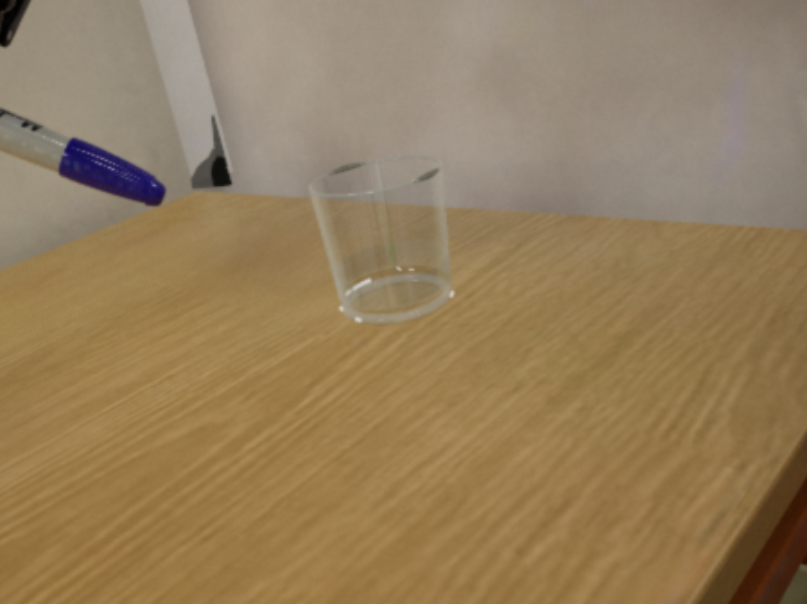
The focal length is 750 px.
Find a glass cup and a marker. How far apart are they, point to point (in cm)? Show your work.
Glass cup: pixel (407, 228), depth ≈ 42.9 cm
Marker: pixel (81, 158), depth ≈ 37.0 cm
Difference in the image plane ≈ 17.0 cm
Depth difference = 42.9 - 37.0 = 5.9 cm
Straight-line distance = √(difference in the image plane² + depth difference²) = √(17.0² + 5.9²) = 18.0 cm
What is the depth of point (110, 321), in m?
0.577
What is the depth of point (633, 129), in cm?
58.1
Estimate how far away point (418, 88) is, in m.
0.714
